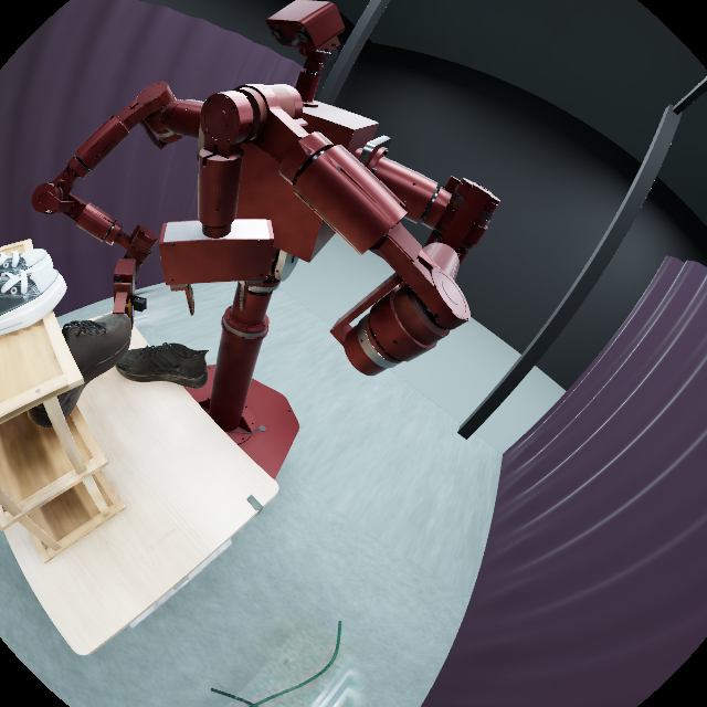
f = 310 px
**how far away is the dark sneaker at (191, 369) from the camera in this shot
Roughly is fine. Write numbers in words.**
Seventy-four centimetres.

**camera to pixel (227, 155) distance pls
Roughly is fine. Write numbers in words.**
Twenty-four centimetres.

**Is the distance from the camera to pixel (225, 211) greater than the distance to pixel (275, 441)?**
No.

